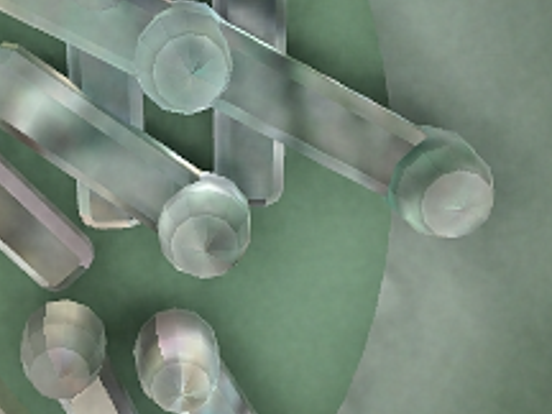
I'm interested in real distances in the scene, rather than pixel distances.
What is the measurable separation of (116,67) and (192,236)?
0.092 feet

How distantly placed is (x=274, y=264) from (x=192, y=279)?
0.047 ft

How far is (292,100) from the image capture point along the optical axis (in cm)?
13.2

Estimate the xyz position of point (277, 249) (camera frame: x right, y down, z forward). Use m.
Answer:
(0.000, 0.007, 0.163)

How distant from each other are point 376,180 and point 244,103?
0.88 inches

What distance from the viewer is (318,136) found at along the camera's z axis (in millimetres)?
134

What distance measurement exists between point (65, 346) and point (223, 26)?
0.188ft

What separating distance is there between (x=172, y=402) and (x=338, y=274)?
3.7cm

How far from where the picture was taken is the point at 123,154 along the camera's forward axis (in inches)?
5.45

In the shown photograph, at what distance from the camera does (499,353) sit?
0.15m

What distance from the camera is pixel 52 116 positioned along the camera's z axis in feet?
0.45

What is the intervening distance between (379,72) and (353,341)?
48mm

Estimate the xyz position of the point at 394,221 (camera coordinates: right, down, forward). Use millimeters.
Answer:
(20, 3, 164)

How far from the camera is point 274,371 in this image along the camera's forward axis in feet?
0.56

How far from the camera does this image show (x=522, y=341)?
0.15m

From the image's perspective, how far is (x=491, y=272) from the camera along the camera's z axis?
0.15m

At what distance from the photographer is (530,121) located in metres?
0.14

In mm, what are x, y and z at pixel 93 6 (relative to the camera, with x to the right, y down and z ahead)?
(-25, -27, 128)
